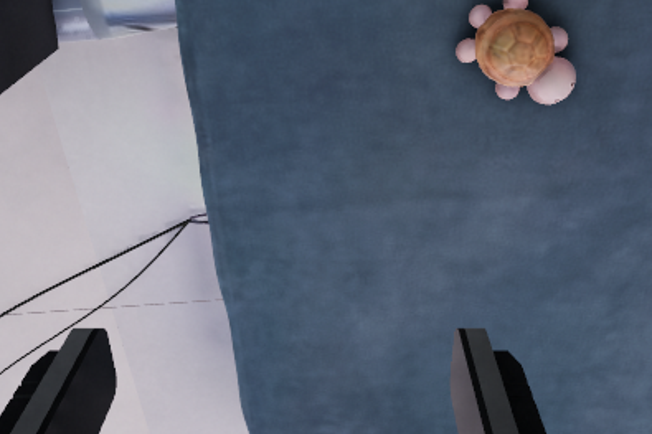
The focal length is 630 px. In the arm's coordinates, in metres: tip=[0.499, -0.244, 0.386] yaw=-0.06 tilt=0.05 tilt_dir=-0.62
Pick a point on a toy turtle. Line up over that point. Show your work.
Toy turtle: at (507, 51)
Going straight down, the gripper lands at: (301, 40)
Offset right in the picture ≈ 0.130 m
Offset up in the picture ≈ -0.002 m
Picture right, in the arm's axes = (cos(yaw), sin(yaw)) = (cos(-0.06), sin(-0.06)) = (0.998, -0.060)
Picture up, in the arm's axes = (-sin(yaw), cos(yaw)) = (0.060, 0.998)
Move = offset right · picture right + offset up · picture up = 0.130 · (0.998, -0.060) + (-0.002) · (0.060, 0.998) = (0.130, -0.010) m
Target = tip + move = (0.499, -0.244) + (0.130, -0.010) = (0.629, -0.254) m
Length of the move = √(0.130² + (-0.010)²) = 0.130 m
Lined up before moving (within 0.02 m)? 0.130 ≥ 0.02, so no
